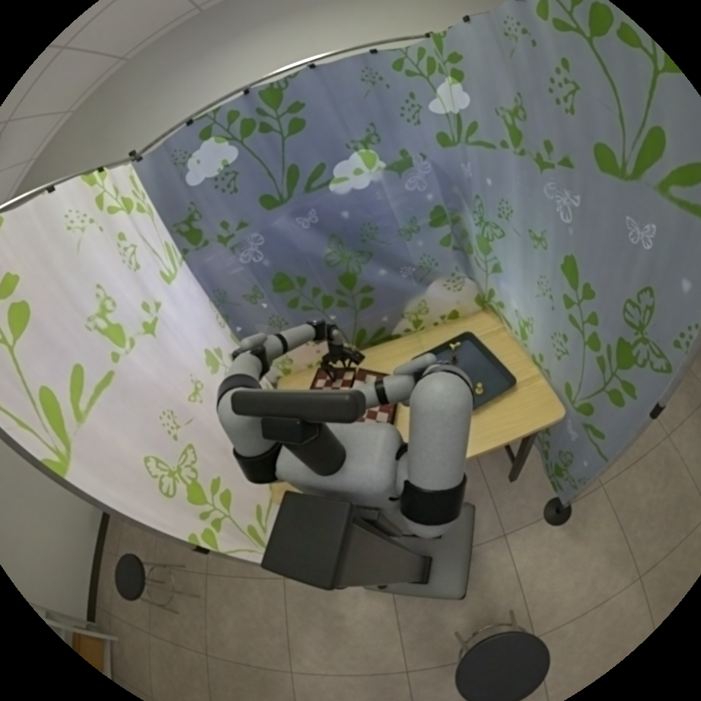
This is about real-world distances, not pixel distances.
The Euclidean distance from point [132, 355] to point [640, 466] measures 2218 mm.
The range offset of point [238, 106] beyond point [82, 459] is 252 mm.
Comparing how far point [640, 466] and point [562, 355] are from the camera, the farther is point [640, 466].
